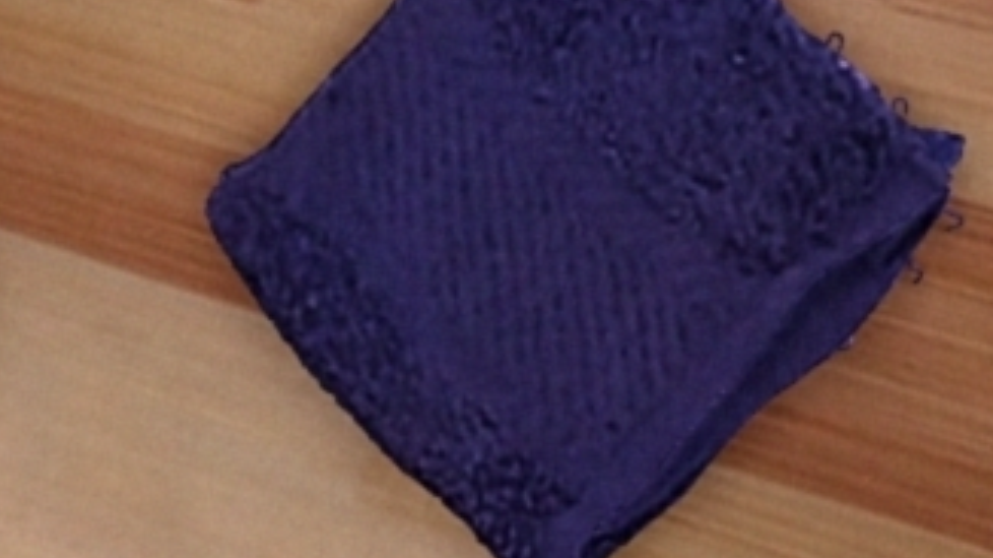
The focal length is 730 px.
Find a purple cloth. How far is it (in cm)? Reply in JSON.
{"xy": [616, 74], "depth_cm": 13.2}
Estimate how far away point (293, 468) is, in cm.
14.8
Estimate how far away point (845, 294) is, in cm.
13.1
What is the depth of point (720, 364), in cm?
12.6
